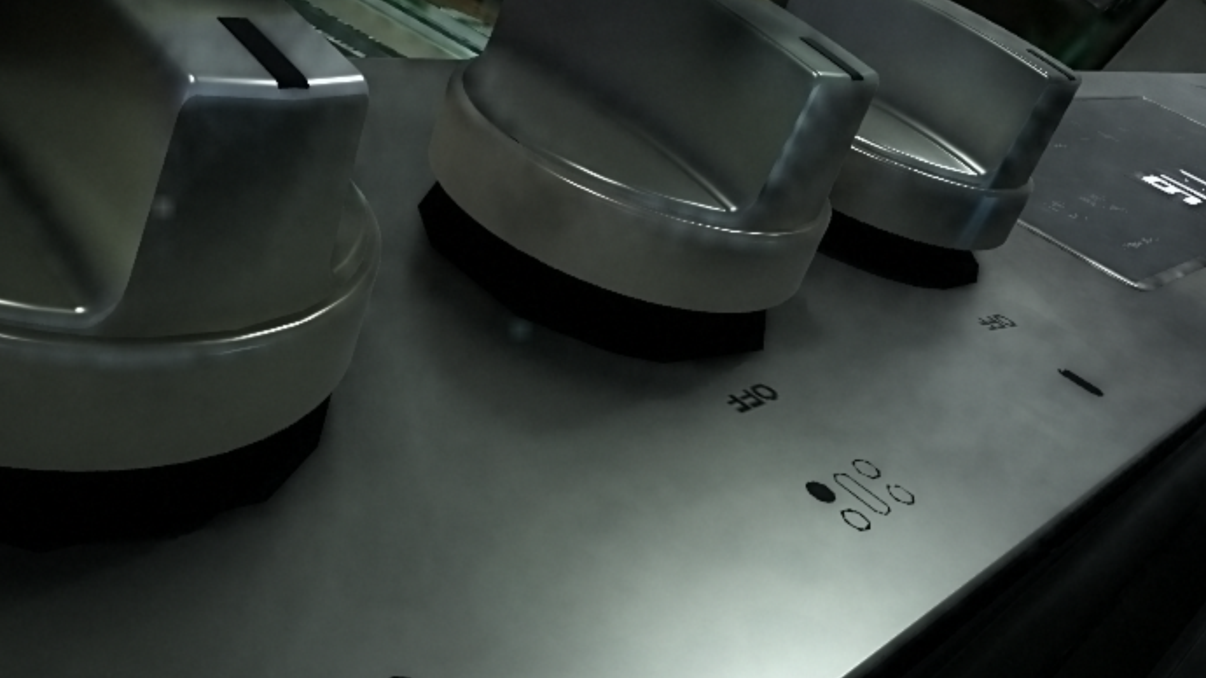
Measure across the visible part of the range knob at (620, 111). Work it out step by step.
Physical size ≈ 5.1 cm
Edge pixels: (485, 44), (831, 216)
Size in pixels = sqrt((831 - 485)^2 + (216 - 44)^2) = 386 px
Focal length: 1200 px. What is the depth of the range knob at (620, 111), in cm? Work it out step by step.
Distance from the camera = focal length * physical size / size in pixels = 1200 * 5.1 / 386 = 15.9 cm
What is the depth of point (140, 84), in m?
0.079
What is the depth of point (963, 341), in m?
0.183
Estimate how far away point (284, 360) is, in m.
0.092
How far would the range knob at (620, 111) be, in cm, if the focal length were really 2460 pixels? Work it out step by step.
Distance from the camera = focal length * physical size / size in pixels = 2460 * 5.1 / 386 = 32.5 cm
